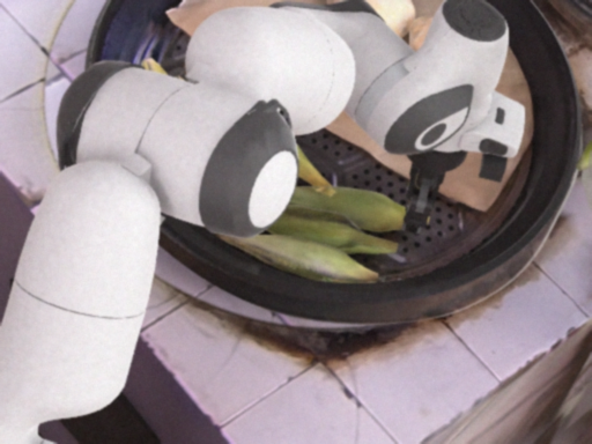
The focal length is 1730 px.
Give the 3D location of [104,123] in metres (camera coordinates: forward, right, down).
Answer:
(1.426, -0.158, -0.081)

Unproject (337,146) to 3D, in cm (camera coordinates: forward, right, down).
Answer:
(215.7, 5.1, -9.4)

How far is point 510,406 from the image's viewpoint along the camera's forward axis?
2100 mm

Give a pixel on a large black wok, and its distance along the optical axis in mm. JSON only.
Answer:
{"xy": [538, 45], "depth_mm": 2240}

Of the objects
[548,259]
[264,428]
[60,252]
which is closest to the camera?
[60,252]

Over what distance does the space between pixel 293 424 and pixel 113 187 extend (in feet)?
2.097

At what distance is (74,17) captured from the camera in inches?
87.56

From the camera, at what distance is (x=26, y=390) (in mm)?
1385

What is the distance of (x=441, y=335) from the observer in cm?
202.1

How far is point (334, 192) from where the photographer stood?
6.809 ft

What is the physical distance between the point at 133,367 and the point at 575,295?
53.5 cm

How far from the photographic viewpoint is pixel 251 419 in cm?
193.1

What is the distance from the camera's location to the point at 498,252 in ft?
6.719

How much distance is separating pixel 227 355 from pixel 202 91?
1.971 feet

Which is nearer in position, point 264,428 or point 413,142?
point 413,142

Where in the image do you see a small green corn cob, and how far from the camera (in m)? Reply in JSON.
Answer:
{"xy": [294, 219], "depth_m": 2.045}

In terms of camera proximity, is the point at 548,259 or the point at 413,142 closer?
the point at 413,142

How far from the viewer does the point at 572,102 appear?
2178 millimetres

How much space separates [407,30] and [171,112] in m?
0.869
